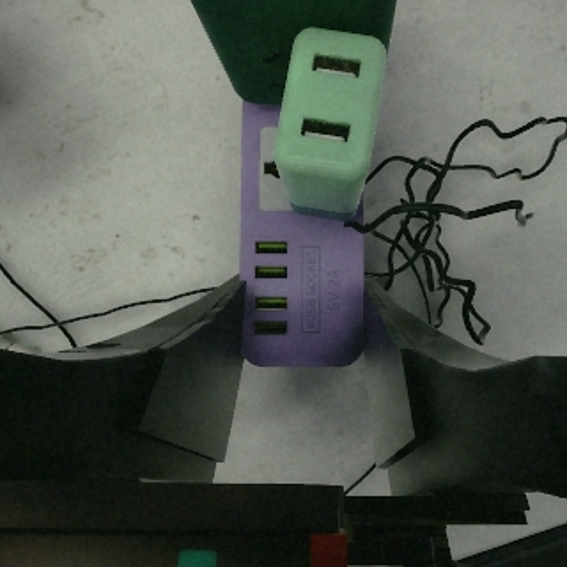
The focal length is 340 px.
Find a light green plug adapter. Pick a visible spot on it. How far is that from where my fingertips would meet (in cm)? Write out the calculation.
Where the fingertips would meet: pixel (303, 271), depth ≈ 14.2 cm
Light green plug adapter: pixel (312, 158), depth ≈ 8.8 cm
Forward = object depth − fingertip depth = 8.8 − 14.2 = -5.4 cm
Right of the fingertips ≈ 0.6 cm
Down from the fingertips ≈ -2.8 cm
Distance = √(forward² + right² + down²) = √((-5.4)² + 0.6² + (-2.8)²) = 6.1 cm
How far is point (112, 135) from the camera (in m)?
0.187
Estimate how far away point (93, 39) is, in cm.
18.7
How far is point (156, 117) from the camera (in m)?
0.185
